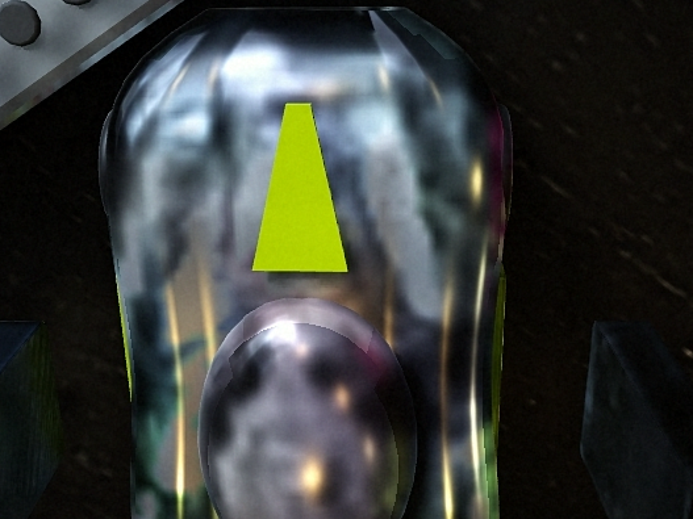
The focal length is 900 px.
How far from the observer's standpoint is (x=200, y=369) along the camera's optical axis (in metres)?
0.121

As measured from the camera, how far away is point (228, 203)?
114 mm

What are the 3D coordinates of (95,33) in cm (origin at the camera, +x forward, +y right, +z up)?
(11.6, -3.2, 2.9)

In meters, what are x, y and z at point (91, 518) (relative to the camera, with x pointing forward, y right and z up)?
(0.158, -0.045, -0.045)

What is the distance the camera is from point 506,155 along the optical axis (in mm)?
112

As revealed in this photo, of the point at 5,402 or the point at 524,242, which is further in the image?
the point at 524,242

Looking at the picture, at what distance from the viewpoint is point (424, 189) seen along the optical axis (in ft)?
0.365

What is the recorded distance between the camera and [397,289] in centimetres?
11.6

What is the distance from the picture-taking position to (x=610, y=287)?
0.444 ft

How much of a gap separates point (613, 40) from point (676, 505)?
6.4 cm

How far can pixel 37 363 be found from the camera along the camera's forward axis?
11.7 cm

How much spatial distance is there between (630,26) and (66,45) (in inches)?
2.95

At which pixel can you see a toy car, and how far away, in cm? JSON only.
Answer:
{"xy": [376, 164], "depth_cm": 11.2}

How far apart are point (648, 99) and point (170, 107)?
0.065m

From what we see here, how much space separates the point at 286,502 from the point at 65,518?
6.3cm

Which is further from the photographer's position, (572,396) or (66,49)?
(572,396)

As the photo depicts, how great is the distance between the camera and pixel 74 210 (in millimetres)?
137

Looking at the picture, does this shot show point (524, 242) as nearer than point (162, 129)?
No
